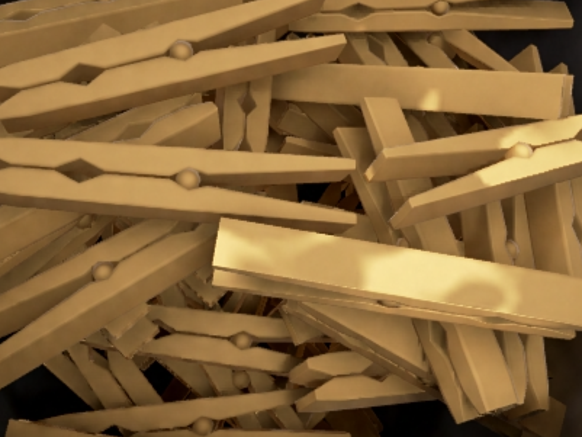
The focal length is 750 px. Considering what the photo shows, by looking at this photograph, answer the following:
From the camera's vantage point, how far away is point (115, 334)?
16.7 centimetres

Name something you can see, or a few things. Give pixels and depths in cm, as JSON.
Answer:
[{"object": "clothespin", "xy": [183, 190], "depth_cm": 15.6}]

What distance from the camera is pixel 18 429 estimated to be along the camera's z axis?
0.561ft

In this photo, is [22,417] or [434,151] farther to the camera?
[22,417]

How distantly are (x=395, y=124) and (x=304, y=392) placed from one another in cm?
7.1

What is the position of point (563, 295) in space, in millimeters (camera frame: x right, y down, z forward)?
(56, 16, 155)

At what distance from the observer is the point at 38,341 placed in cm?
15.6

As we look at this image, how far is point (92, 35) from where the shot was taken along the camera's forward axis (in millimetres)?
197

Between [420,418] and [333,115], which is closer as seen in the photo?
[333,115]

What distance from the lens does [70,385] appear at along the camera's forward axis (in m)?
0.204

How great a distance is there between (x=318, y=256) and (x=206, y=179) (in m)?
0.030

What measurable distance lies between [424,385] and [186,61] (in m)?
0.095

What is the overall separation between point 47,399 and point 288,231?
6.15 inches

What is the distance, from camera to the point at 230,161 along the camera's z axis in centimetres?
16.0

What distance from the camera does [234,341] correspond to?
0.628 feet

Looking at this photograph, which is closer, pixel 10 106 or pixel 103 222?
pixel 10 106

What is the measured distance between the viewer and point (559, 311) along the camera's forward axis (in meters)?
0.154

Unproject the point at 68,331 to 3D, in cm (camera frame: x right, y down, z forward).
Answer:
(-4.8, 2.4, 16.1)
